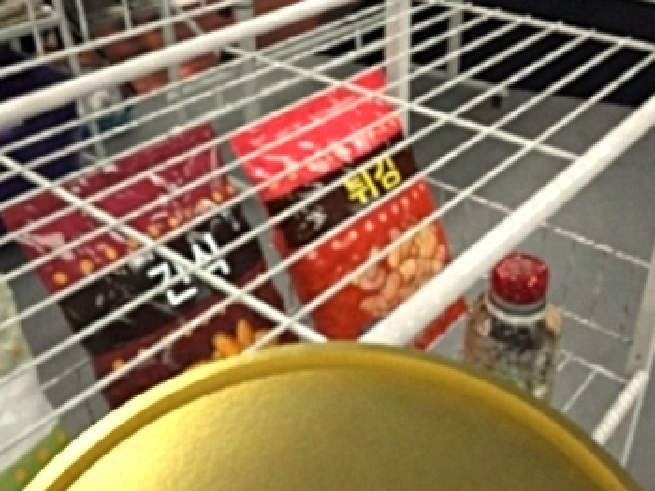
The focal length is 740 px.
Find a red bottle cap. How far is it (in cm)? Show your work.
Location: (521, 268)
Edges: (492, 274), (548, 282)
Size in pixels = √((548 - 492)² + (282 - 274)²) = 57 px
Actual size ≈ 3.6 cm
Depth = focal length × actual size / size in pixels = 740 × 3.6 / 57 = 46.7 cm
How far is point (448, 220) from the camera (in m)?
1.851
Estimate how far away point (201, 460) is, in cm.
8.8
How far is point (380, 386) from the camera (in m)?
0.096
